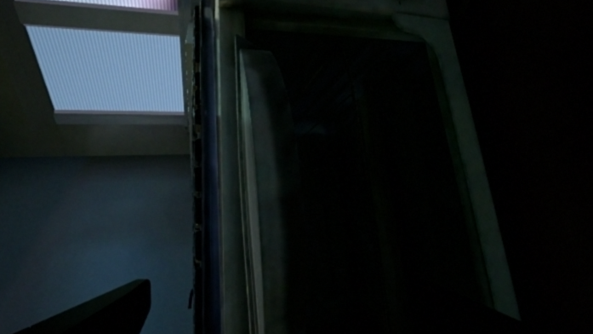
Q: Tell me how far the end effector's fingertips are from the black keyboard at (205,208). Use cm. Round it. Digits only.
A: 12
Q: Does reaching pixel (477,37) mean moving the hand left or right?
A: right
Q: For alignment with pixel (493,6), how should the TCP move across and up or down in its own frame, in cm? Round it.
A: right 16 and up 15
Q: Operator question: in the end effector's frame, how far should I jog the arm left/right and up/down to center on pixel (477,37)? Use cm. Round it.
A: right 16 and up 13
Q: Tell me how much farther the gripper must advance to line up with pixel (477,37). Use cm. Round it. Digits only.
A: 14
